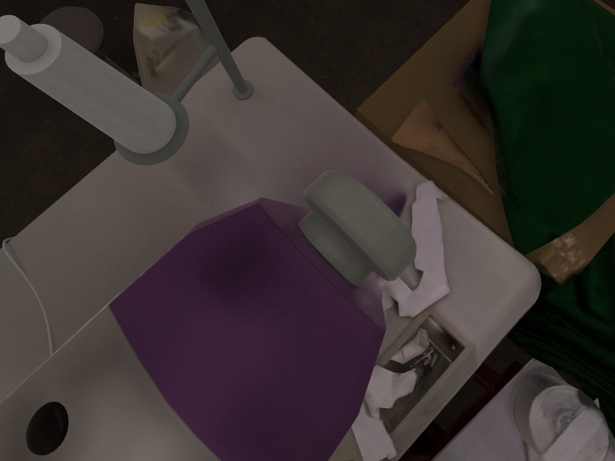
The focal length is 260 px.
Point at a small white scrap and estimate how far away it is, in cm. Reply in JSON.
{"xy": [421, 341], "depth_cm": 31.2}
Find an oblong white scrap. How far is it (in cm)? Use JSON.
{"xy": [368, 435], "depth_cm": 28.9}
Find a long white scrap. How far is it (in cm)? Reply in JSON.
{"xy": [423, 220], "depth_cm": 33.2}
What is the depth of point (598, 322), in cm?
40.2
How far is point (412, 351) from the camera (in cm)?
31.2
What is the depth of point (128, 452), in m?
0.089
